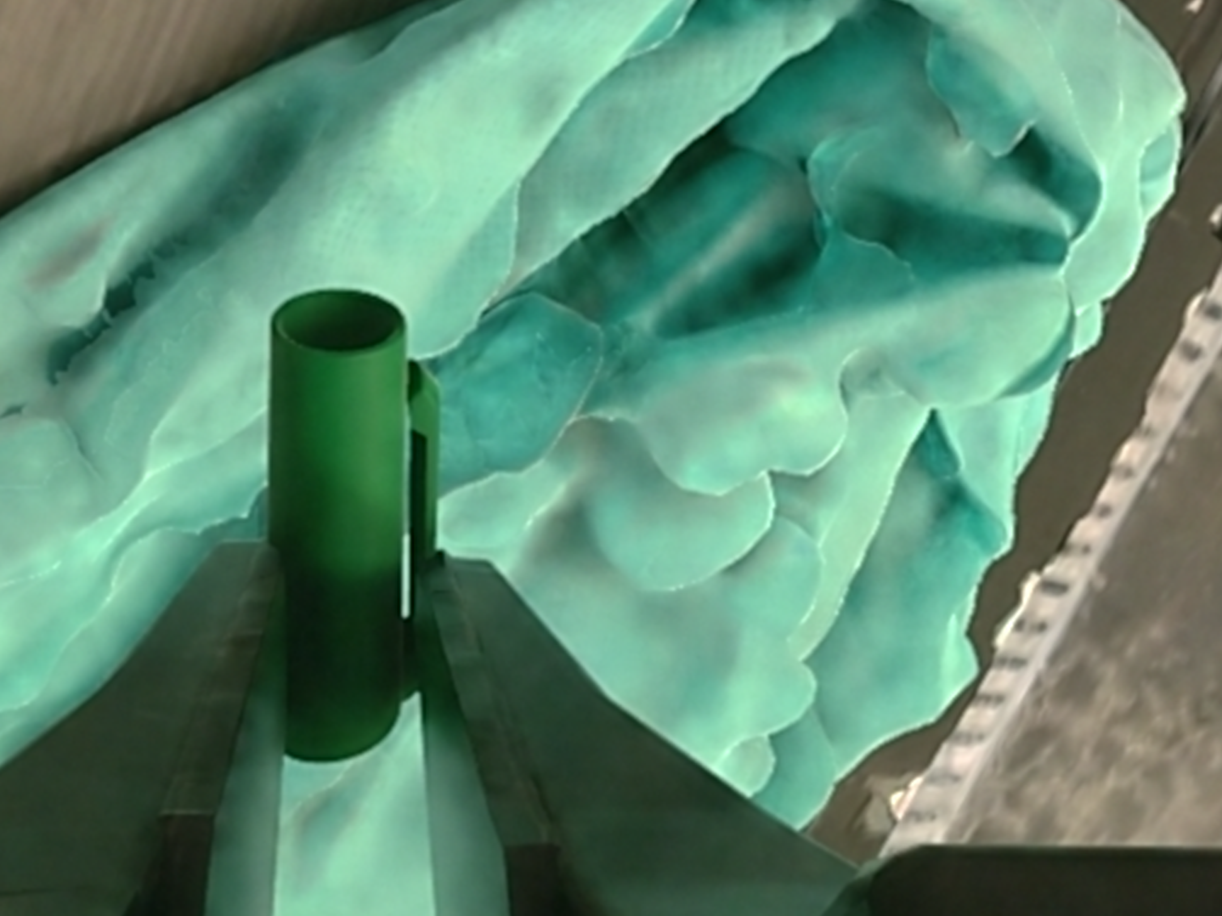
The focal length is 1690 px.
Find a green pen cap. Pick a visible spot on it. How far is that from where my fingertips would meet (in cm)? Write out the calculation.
Where the fingertips would meet: pixel (350, 534), depth ~ 14.0 cm
Green pen cap: pixel (314, 392), depth ~ 12.9 cm
Ahead = object depth - fingertip depth = 12.9 - 14.0 = -1.1 cm
Right of the fingertips ~ -0.3 cm
Down from the fingertips ~ -1.3 cm
Straight-line distance = sqrt(ahead**2 + right**2 + down**2) = sqrt((-1.1)**2 + (-0.3)**2 + (-1.3)**2) = 1.7 cm
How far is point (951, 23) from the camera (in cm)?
21.8
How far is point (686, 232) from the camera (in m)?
0.250
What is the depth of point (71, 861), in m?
0.078
